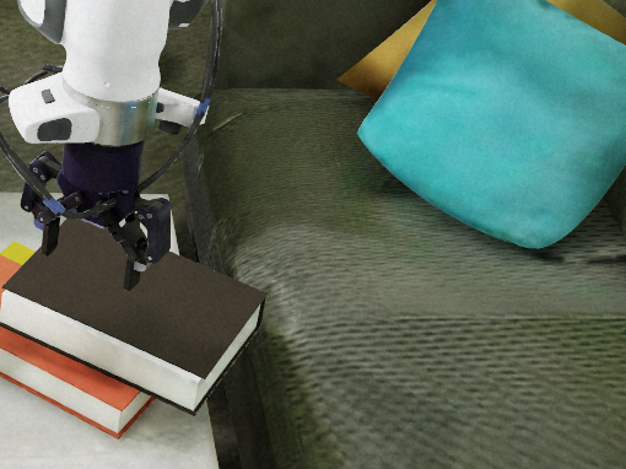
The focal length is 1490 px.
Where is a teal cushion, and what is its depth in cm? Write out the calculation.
Pixel: (541, 154)
Edge pixels: (407, 53), (618, 174)
Size in pixels = sqrt((618 - 407)**2 + (174 - 53)**2) = 243 px
Real size ~ 30.1 cm
Depth = focal length * real size / size in pixels = 1490 * 30.1 / 243 = 184.6 cm
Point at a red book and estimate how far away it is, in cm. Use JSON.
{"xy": [98, 393], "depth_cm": 152.0}
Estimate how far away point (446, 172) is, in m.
1.853
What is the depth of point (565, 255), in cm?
187.0
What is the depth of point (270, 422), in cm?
165.6
